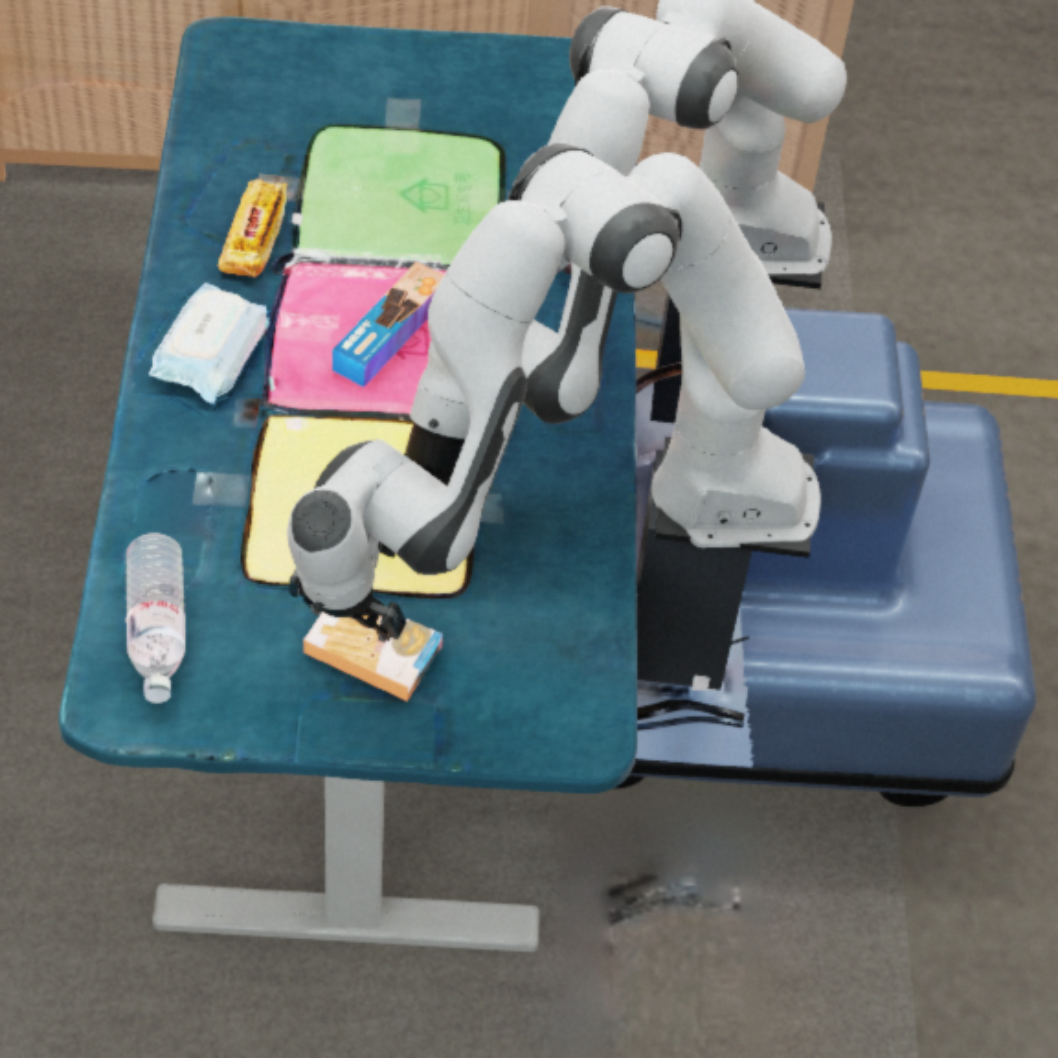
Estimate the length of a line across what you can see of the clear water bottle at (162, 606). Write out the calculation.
Actual span ≈ 7.0 cm
Endpoints: (126, 606), (183, 606)
Apparent span = 183 - 126 = 57 px
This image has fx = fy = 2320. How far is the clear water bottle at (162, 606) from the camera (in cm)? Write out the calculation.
Depth = focal length × actual span / apparent span = 2320 × 7.0 / 57 = 284.9 cm
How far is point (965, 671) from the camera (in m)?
3.371
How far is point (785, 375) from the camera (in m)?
2.755
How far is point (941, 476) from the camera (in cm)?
361.5
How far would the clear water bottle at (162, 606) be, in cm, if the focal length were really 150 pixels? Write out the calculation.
Depth = focal length × actual span / apparent span = 150 × 7.0 / 57 = 18.4 cm
